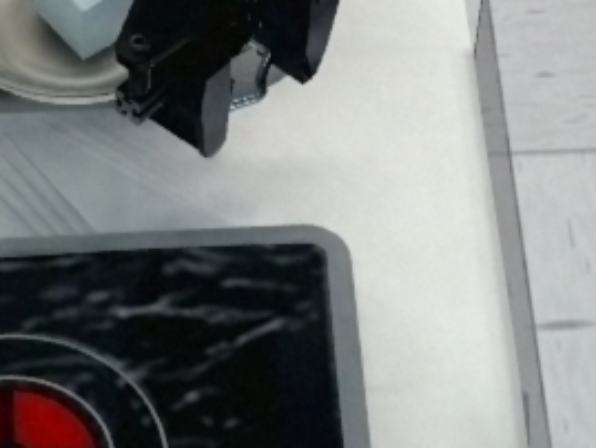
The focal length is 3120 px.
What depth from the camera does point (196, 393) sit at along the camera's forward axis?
914 mm

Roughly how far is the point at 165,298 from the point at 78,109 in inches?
3.13

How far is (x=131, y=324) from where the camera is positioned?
92.8 cm

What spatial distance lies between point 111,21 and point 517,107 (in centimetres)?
92.2

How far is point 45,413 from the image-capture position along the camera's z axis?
0.908 metres

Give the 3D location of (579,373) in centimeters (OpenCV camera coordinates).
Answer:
(15.8, 8.4, 174.8)

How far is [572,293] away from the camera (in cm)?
178.0

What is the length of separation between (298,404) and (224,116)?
0.087 metres

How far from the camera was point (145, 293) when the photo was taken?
93.5cm

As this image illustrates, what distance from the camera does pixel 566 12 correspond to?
1.904 meters

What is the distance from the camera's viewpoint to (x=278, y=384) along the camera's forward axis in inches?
36.12

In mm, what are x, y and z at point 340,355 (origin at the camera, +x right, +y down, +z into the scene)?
(12, 39, 924)

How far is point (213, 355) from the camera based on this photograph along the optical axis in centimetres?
92.2

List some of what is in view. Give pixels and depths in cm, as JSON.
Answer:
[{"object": "light blue gray cube", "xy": [83, 14], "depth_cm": 94.4}]
